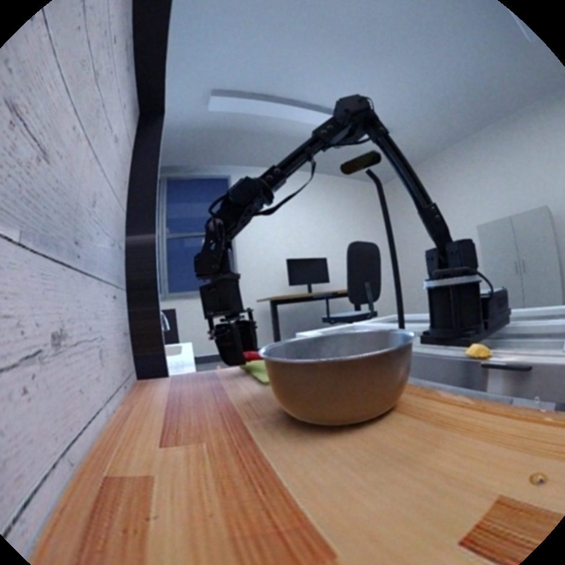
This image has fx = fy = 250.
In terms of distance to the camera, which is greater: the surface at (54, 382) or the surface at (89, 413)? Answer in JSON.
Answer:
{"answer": "surface at (89, 413)"}
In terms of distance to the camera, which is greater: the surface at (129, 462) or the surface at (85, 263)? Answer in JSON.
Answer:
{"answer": "surface at (85, 263)"}
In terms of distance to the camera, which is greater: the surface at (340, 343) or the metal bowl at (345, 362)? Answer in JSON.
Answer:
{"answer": "surface at (340, 343)"}
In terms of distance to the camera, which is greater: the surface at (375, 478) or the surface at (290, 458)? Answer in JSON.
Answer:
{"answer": "surface at (290, 458)"}
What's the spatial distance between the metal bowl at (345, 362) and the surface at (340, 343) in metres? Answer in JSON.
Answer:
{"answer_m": 0.113}
